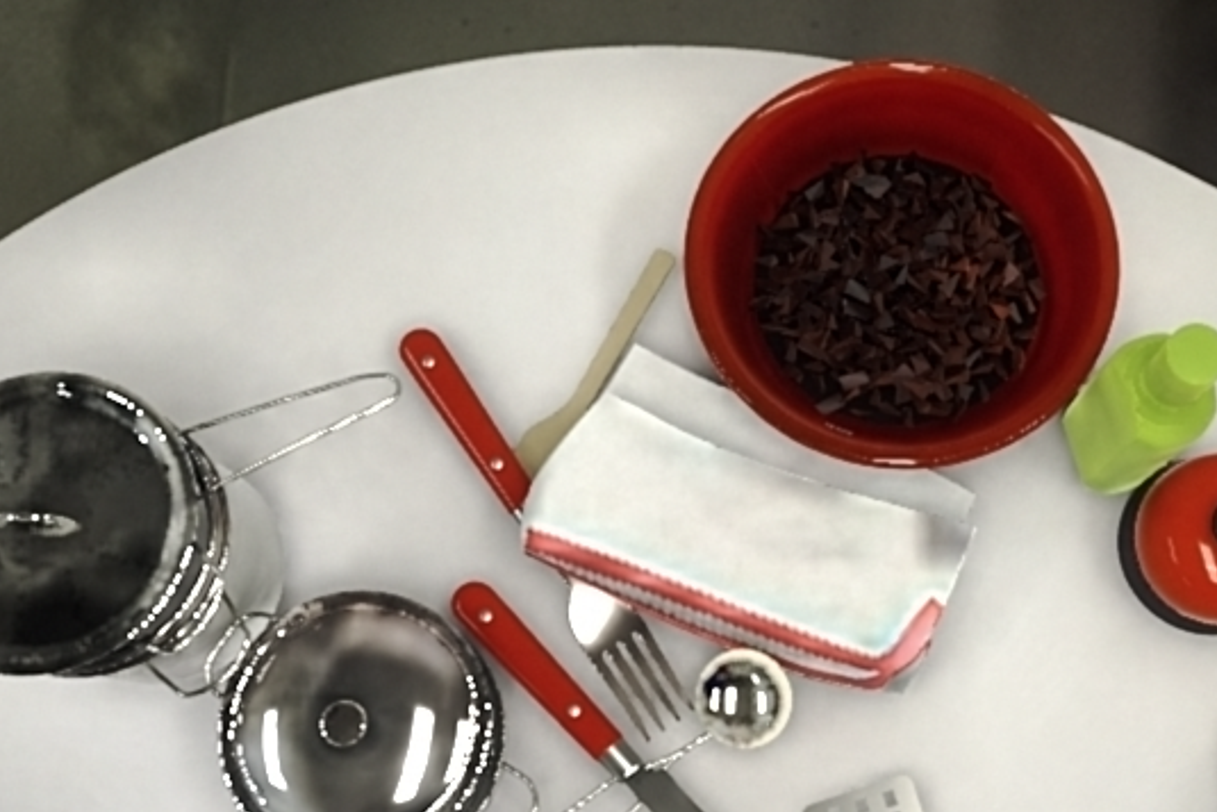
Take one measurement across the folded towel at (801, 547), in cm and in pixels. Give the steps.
Actual size ≈ 15.7 cm
Opposite edges: (559, 443), (943, 608)
Size in the image = √((943 - 559)² + (608 - 443)²) = 418 px
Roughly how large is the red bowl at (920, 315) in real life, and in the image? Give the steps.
Actual size ≈ 16.3 cm
Opposite edges: (698, 332), (1107, 196)
Size in the image = √((1107 - 698)² + (332 - 196)²) = 431 px
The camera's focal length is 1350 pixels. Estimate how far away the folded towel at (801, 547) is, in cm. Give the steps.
Depth = focal length · actual size / size in the image = 1350 · 15.7 / 418 = 50.7 cm
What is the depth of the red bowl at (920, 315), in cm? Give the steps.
Depth = focal length · actual size / size in the image = 1350 · 16.3 / 431 = 51.1 cm
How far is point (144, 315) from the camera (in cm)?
55.3
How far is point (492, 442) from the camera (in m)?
0.53
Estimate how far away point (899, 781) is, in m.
0.51
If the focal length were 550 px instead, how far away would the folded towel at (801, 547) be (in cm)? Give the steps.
Depth = focal length · actual size / size in the image = 550 · 15.7 / 418 = 20.7 cm
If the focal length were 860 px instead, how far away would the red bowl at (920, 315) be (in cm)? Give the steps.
Depth = focal length · actual size / size in the image = 860 · 16.3 / 431 = 32.5 cm
